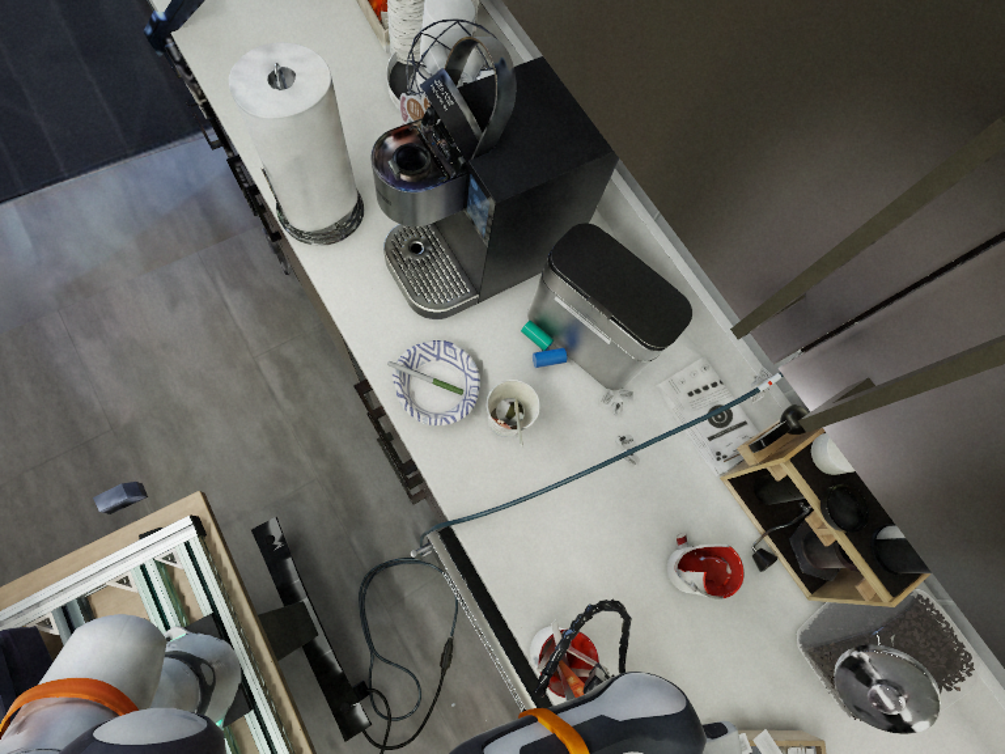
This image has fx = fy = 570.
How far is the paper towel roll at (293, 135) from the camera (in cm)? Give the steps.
True size: about 13.9 cm
Edges: (257, 152), (339, 116)
Apparent size = sqrt((339 - 257)^2 + (152 - 116)^2) = 90 px
Distance = focal length * true size / apparent size = 570 * 13.9 / 90 = 88.0 cm
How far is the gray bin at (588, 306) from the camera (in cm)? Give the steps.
True size: about 23.4 cm
Edges: (547, 258), (659, 354)
Apparent size = sqrt((659 - 547)^2 + (354 - 258)^2) = 148 px
Distance = focal length * true size / apparent size = 570 * 23.4 / 148 = 90.1 cm
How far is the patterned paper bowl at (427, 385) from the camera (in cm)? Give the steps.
True size: about 15.2 cm
Edges: (396, 394), (478, 371)
Apparent size = sqrt((478 - 396)^2 + (394 - 371)^2) = 85 px
Distance = focal length * true size / apparent size = 570 * 15.2 / 85 = 101.9 cm
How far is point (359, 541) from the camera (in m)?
1.76
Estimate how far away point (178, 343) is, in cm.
188.7
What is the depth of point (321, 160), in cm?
91.7
